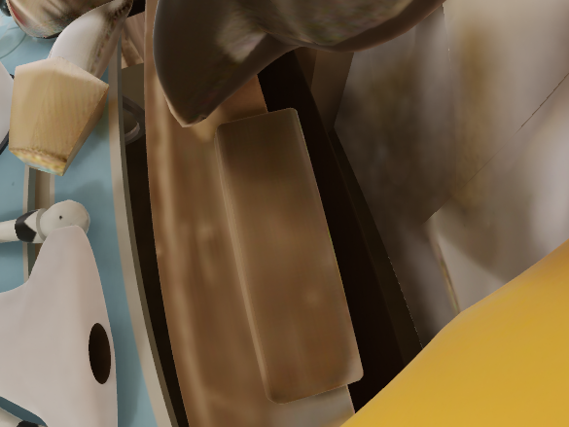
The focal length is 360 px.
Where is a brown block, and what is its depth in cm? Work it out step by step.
Location: (252, 158)
Opposite edges: (237, 267), (332, 244)
Apparent size = √((332 − 237)² + (267 − 244)²) = 98 px
Physical size ≈ 2.3 cm
Distance = focal length × physical size ÷ apparent size = 360 × 2.3 ÷ 98 = 8.4 cm
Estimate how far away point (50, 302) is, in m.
0.090
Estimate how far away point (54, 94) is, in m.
0.129
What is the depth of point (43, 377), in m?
0.081
